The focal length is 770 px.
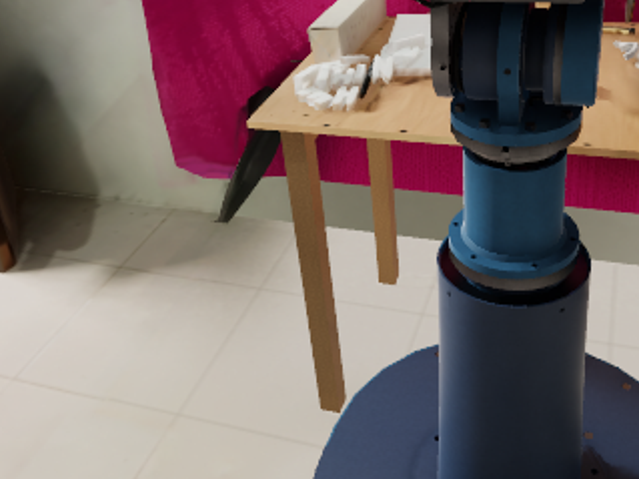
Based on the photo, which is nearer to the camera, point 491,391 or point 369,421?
point 491,391

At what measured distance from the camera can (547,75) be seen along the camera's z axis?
2.116 feet

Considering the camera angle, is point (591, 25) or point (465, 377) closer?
point (591, 25)

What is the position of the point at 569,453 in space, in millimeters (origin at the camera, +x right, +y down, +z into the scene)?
(289, 244, 910)

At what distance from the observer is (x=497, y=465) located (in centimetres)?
90.0

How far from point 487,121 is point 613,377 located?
2.109 ft

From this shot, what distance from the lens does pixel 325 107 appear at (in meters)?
1.183

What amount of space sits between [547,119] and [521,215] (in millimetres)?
99

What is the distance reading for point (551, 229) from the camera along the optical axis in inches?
29.84

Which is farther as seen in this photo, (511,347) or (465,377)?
(465,377)

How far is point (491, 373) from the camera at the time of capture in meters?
0.826

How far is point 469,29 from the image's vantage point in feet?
2.157

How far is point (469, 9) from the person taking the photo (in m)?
0.663

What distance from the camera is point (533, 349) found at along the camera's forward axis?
79.6cm

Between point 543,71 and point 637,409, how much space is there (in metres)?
0.665

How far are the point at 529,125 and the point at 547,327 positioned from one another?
22.2cm

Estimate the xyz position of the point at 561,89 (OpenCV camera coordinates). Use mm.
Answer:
(211, -131, 651)
